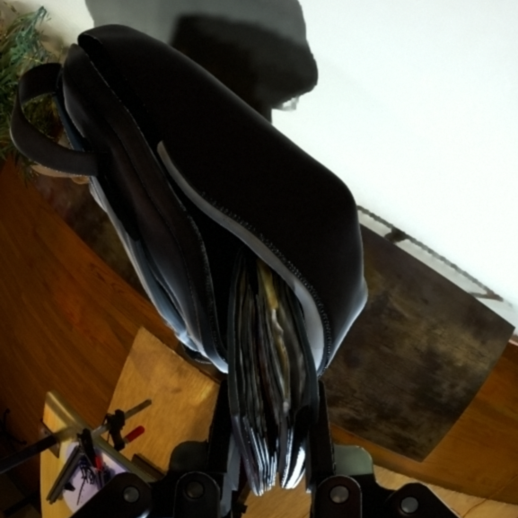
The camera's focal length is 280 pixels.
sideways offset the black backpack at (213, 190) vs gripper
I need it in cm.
2.5 left
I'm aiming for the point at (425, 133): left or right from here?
right
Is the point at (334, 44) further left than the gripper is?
nope
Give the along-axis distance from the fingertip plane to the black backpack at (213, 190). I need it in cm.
4.4
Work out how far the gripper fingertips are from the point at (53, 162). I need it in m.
0.134
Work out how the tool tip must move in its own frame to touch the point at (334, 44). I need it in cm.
3.6 right, 14.9 up, 12.8 forward
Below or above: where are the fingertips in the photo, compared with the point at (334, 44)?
below
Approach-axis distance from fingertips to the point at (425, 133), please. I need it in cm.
14.4
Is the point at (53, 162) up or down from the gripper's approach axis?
up
